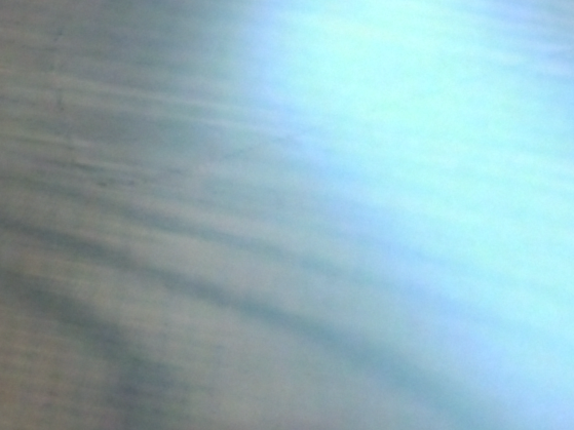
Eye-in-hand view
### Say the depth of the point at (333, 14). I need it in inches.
9.2 in

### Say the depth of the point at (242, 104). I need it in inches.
8.7 in

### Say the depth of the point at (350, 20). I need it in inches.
9.2 in

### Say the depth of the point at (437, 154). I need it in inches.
8.5 in

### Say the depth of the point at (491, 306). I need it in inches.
7.9 in

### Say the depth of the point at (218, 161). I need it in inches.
8.5 in

